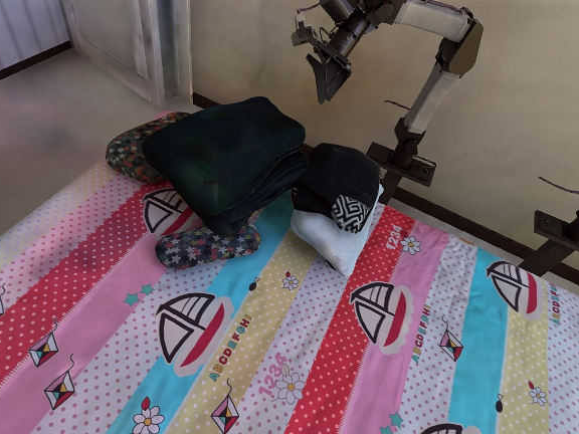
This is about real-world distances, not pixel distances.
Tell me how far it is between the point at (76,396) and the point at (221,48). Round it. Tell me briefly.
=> Around 160 centimetres.
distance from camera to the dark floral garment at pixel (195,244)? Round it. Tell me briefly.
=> About 91 centimetres.
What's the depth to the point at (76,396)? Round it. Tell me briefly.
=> Roughly 70 centimetres from the viewpoint.
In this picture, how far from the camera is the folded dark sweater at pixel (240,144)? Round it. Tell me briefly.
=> That's 87 centimetres.
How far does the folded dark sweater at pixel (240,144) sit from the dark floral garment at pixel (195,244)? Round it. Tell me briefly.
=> I get 26 centimetres.
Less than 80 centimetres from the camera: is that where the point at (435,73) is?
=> no
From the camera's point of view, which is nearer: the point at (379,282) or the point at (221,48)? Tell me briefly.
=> The point at (379,282) is the nearer one.
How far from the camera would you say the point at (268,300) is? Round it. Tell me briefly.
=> It's roughly 89 centimetres from the lens.
